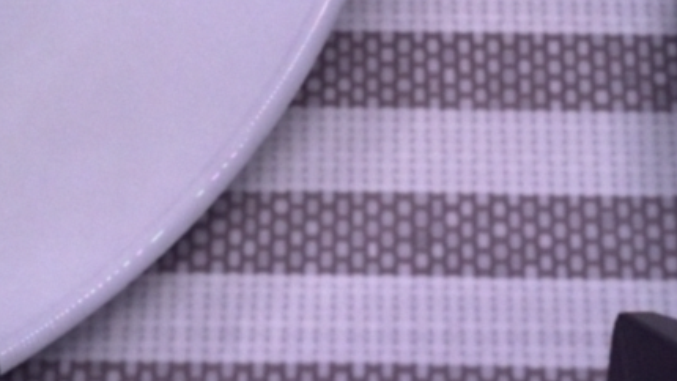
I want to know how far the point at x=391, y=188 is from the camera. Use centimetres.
About 18.2 cm.
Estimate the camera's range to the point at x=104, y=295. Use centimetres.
About 16.1 cm.
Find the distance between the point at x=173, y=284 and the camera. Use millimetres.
About 178 mm.
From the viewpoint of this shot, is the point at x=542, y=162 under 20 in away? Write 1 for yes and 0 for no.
1
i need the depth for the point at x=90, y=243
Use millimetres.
About 165 mm.
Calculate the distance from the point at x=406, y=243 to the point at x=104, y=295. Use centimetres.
About 4.0 cm.
